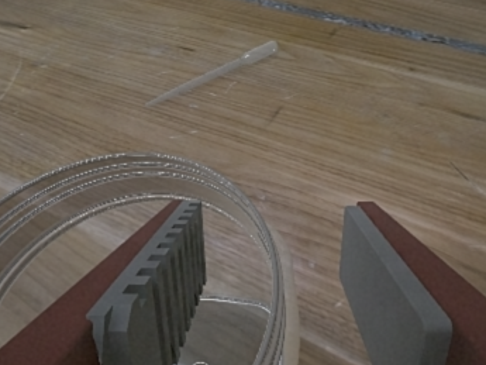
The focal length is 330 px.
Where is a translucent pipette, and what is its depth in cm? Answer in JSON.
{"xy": [204, 78], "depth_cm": 32.0}
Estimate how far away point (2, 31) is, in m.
0.38
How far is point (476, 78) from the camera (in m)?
0.33
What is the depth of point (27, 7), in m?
0.42
